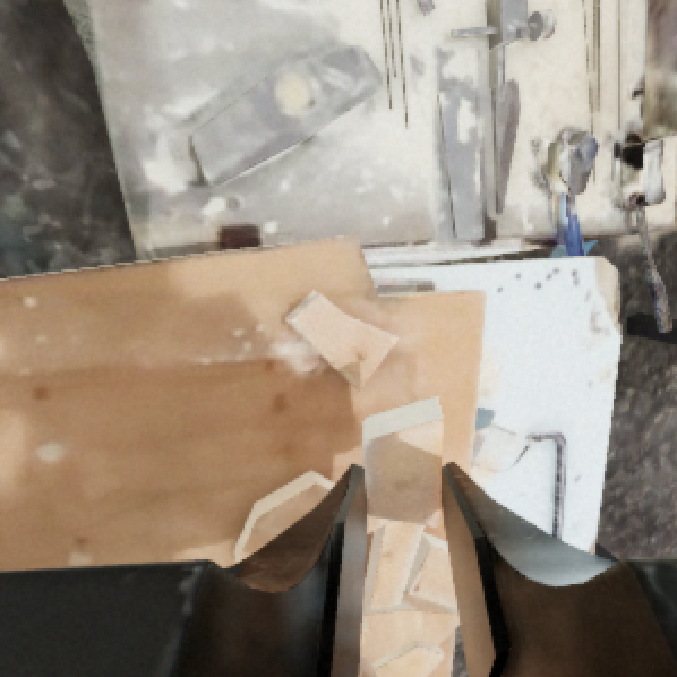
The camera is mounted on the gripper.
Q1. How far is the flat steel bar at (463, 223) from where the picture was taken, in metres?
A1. Depth: 0.302m.

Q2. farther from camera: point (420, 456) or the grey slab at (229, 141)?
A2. The grey slab at (229, 141) is the farther one.

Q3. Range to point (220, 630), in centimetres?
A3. The depth is 3.6cm.

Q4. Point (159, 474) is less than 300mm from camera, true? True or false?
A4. True

